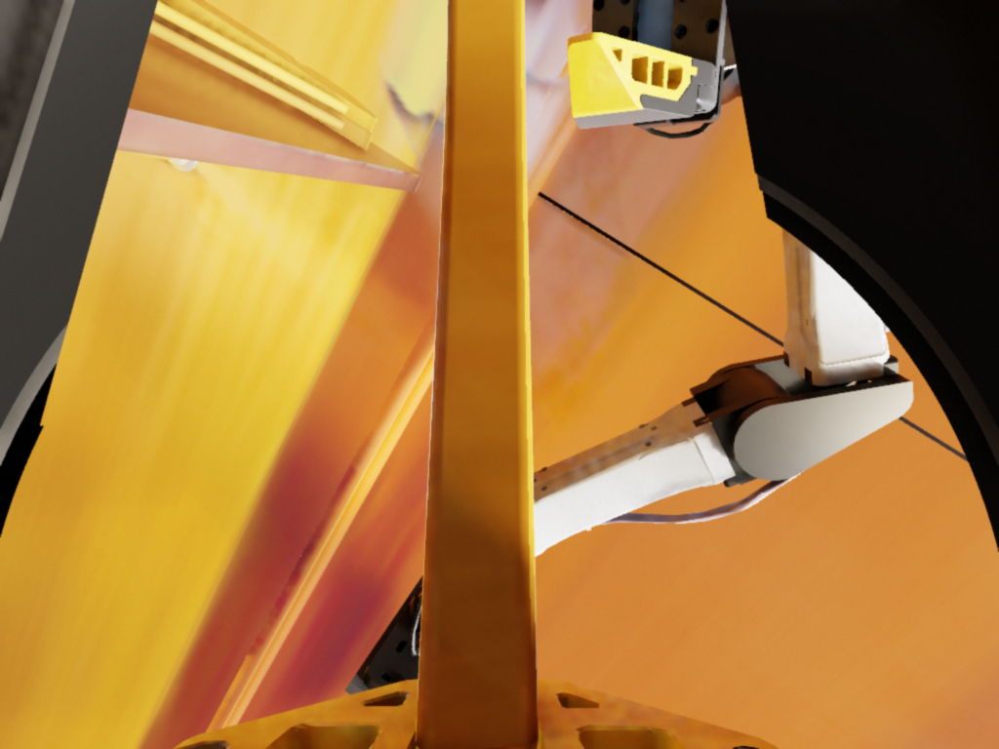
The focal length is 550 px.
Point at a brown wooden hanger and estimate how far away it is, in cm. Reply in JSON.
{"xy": [460, 570], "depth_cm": 7.0}
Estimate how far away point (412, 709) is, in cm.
7.2
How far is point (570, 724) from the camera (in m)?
0.067
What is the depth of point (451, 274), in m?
0.086
